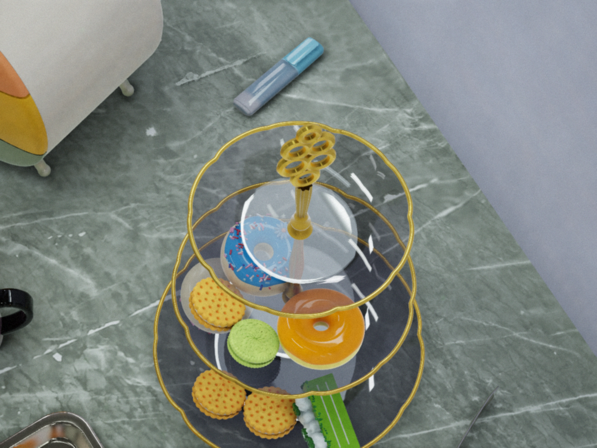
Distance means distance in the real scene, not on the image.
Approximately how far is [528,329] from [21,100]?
0.507 metres

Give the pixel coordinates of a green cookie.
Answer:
[257, 337]

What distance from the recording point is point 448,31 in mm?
1023

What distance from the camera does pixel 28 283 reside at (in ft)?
3.301

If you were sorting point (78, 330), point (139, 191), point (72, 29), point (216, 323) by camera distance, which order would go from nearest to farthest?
point (216, 323) < point (72, 29) < point (78, 330) < point (139, 191)

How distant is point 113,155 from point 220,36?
190 mm

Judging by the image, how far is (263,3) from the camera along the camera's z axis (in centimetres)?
119.6

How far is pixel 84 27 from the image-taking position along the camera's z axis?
0.925 m

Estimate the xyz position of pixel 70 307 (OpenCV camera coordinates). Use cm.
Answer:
(-21.3, 7.8, 99.5)

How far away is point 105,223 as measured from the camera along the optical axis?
104.3cm

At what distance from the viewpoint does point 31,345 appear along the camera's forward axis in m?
0.974

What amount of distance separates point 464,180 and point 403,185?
316 mm

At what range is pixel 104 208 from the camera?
1051mm

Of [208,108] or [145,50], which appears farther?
[208,108]

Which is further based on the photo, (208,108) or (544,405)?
(208,108)

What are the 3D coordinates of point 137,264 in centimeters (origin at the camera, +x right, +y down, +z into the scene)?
(-15.4, 3.9, 102.2)

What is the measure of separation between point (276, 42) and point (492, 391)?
1.509ft

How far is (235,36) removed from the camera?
1.170 metres
